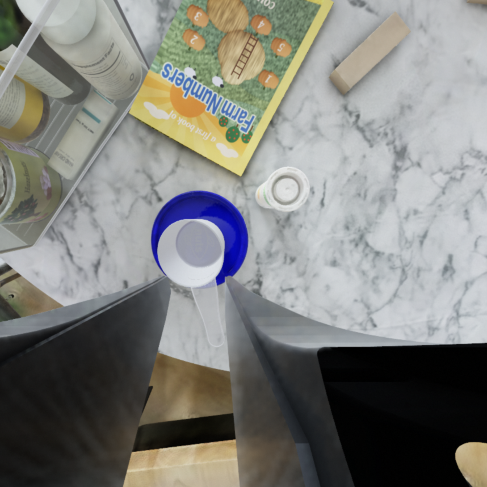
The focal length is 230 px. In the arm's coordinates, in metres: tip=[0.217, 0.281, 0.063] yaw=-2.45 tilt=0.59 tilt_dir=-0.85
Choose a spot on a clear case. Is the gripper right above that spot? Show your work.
Clear case: at (80, 53)
Going straight down, the gripper lands at: (210, 247)
Error right in the picture ≈ -0.089 m
Error up in the picture ≈ 0.145 m
Picture right, in the arm's axes = (cos(yaw), sin(yaw)) = (cos(-2.45), sin(-2.45)) = (-0.770, -0.638)
Picture up, in the arm's axes = (-sin(yaw), cos(yaw)) = (0.638, -0.770)
Move = error right * picture right + error up * picture up = -0.089 * (-0.770, -0.638) + 0.145 * (0.638, -0.770) = (0.161, -0.055) m
Target = tip + move = (0.217, 0.281) + (0.161, -0.055) = (0.378, 0.226) m
Length of the move = sqrt(0.161^2 + (-0.055)^2) = 0.170 m
Lined up (within 0.02 m)? 0.170 >= 0.02, so no
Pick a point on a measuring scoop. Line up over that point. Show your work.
Measuring scoop: at (189, 240)
Going straight down, the gripper lands at: (210, 247)
Error right in the picture ≈ -0.018 m
Error up in the picture ≈ 0.007 m
Picture right, in the arm's axes = (cos(yaw), sin(yaw)) = (cos(-2.45), sin(-2.45)) = (-0.770, -0.638)
Picture up, in the arm's axes = (-sin(yaw), cos(yaw)) = (0.638, -0.770)
Move = error right * picture right + error up * picture up = -0.018 * (-0.770, -0.638) + 0.007 * (0.638, -0.770) = (0.018, 0.006) m
Target = tip + move = (0.217, 0.281) + (0.018, 0.006) = (0.235, 0.287) m
Length of the move = sqrt(0.018^2 + 0.006^2) = 0.019 m
Lined up to begin with (within 0.02 m)? 0.019 < 0.02, so yes
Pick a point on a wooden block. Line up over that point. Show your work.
Wooden block: at (374, 42)
Going straight down, the gripper lands at: (210, 247)
Error right in the picture ≈ 0.159 m
Error up in the picture ≈ 0.195 m
Picture right, in the arm's axes = (cos(yaw), sin(yaw)) = (cos(-2.45), sin(-2.45)) = (-0.770, -0.638)
Picture up, in the arm's axes = (-sin(yaw), cos(yaw)) = (0.638, -0.770)
Move = error right * picture right + error up * picture up = 0.159 * (-0.770, -0.638) + 0.195 * (0.638, -0.770) = (0.002, -0.252) m
Target = tip + move = (0.217, 0.281) + (0.002, -0.252) = (0.219, 0.029) m
Length of the move = sqrt(0.002^2 + (-0.252)^2) = 0.252 m
Lined up to begin with (within 0.02 m)? 0.252 >= 0.02, so no
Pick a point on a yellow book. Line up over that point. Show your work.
Yellow book: at (277, 21)
Going straight down, the gripper lands at: (210, 247)
Error right in the picture ≈ 0.065 m
Error up in the picture ≈ 0.220 m
Picture right, in the arm's axes = (cos(yaw), sin(yaw)) = (cos(-2.45), sin(-2.45)) = (-0.770, -0.638)
Picture up, in the arm's axes = (-sin(yaw), cos(yaw)) = (0.638, -0.770)
Move = error right * picture right + error up * picture up = 0.065 * (-0.770, -0.638) + 0.220 * (0.638, -0.770) = (0.090, -0.211) m
Target = tip + move = (0.217, 0.281) + (0.090, -0.211) = (0.307, 0.070) m
Length of the move = sqrt(0.090^2 + (-0.211)^2) = 0.229 m
Lined up to begin with (within 0.02 m)? 0.229 >= 0.02, so no
